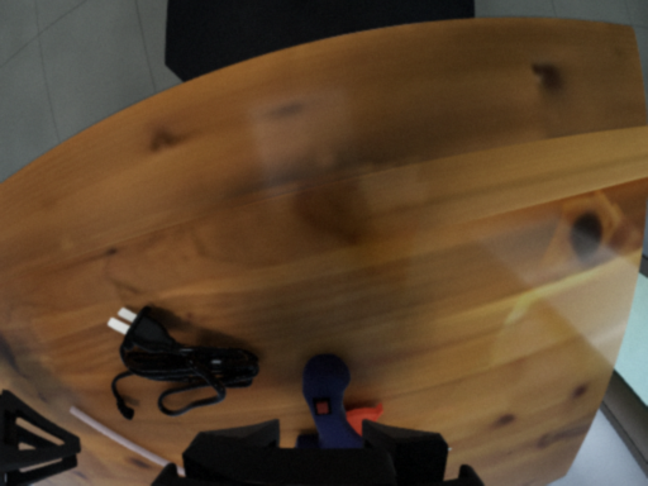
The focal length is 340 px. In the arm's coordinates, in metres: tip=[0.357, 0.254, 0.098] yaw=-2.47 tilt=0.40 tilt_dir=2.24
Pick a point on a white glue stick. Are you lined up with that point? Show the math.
White glue stick: at (138, 448)
Going straight down, the gripper lands at: (320, 412)
Gap right in the picture ≈ -0.171 m
Gap up in the picture ≈ -0.103 m
Picture right, in the arm's axes = (cos(yaw), sin(yaw)) = (cos(-2.47), sin(-2.47)) = (-0.783, -0.622)
Picture up, in the arm's axes = (-sin(yaw), cos(yaw)) = (0.622, -0.783)
Move = gap right × picture right + gap up × picture up = -0.171 × (-0.783, -0.622) + (-0.103) × (0.622, -0.783) = (0.070, 0.187) m
New position = tip + move = (0.357, 0.254) + (0.070, 0.187) = (0.427, 0.441) m
Length of the move = √(0.070² + 0.187²) = 0.200 m
Lined up (within 0.02 m)? 0.200 ≥ 0.02, so no
